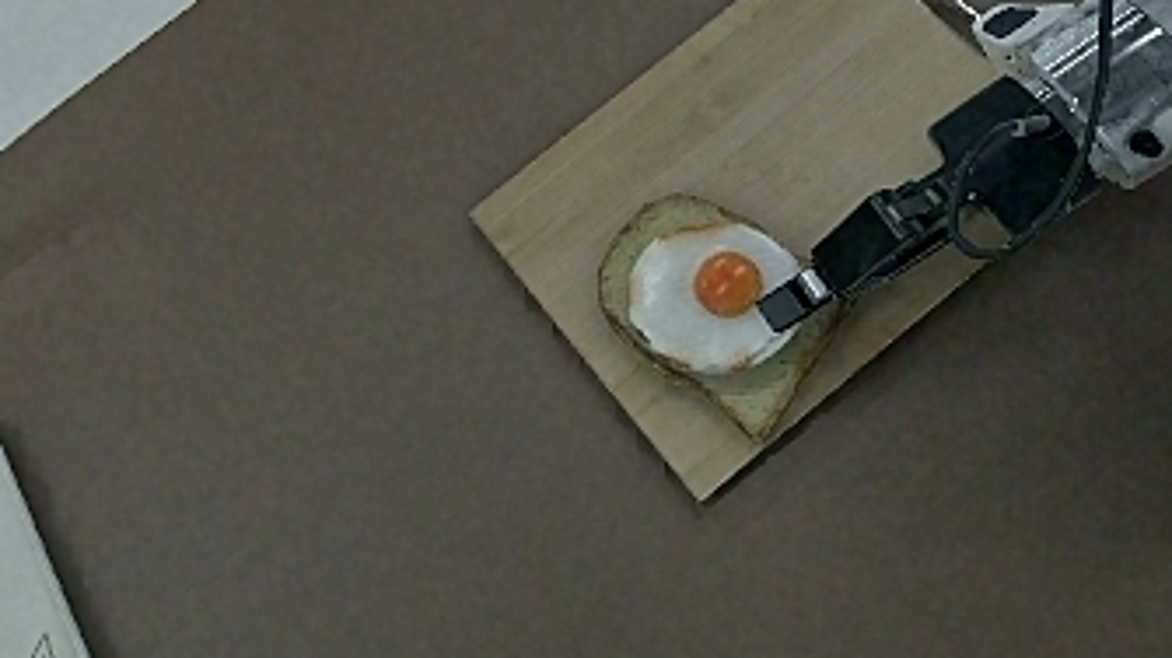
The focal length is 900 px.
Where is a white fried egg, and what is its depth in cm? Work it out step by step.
Pixel: (708, 281)
Endpoints: (713, 224), (713, 373)
Apparent size = 373 - 224 = 149 px
Real size ~ 8.6 cm
Distance from the camera = focal length * real size / apparent size = 900 * 8.6 / 149 = 51.9 cm
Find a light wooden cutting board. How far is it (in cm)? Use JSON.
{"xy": [823, 43], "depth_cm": 61.2}
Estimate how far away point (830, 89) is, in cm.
60.1
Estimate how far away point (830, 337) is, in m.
0.54
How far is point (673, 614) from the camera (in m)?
0.53
